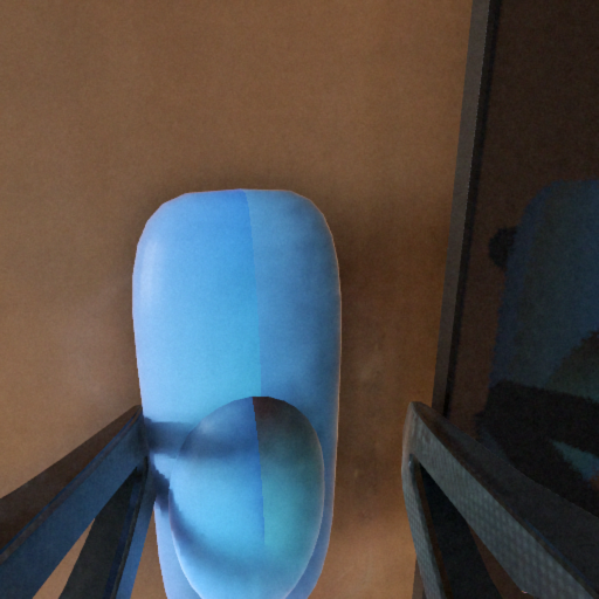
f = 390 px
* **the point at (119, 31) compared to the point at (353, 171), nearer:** the point at (119, 31)
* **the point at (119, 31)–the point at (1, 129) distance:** 3.3 centimeters
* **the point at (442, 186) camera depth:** 12.2 centimeters
